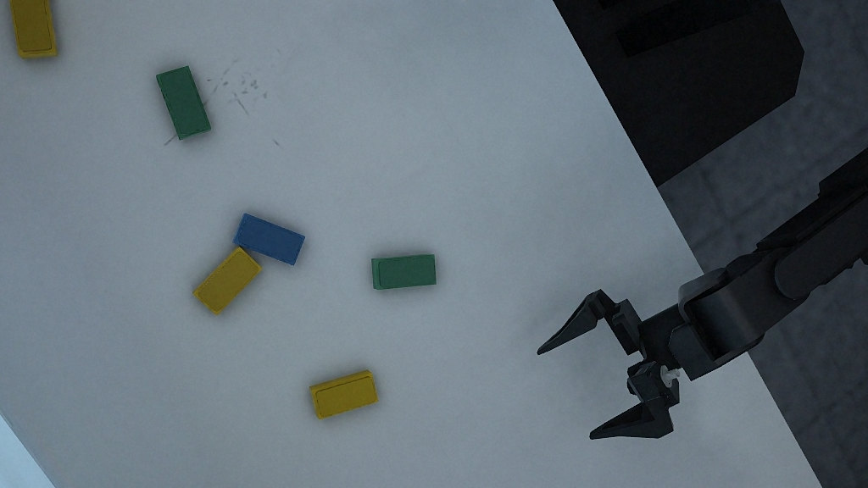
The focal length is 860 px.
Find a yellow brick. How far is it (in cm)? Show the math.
Position in the image: (226, 291)
Edge pixels: (204, 304), (250, 257)
Apparent size = √((250 - 204)² + (304 - 257)²) = 66 px
Real size ≈ 6.3 cm
Distance from the camera = focal length × real size / apparent size = 860 × 6.3 / 66 = 82.1 cm
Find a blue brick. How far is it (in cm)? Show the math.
Position in the image: (258, 240)
Edge pixels: (238, 227), (299, 251)
Apparent size = √((299 - 238)² + (251 - 227)²) = 66 px
Real size ≈ 6.4 cm
Distance from the camera = focal length × real size / apparent size = 860 × 6.4 / 66 = 83.4 cm
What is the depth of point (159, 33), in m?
0.839
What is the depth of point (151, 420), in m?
0.846
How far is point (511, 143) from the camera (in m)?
0.947
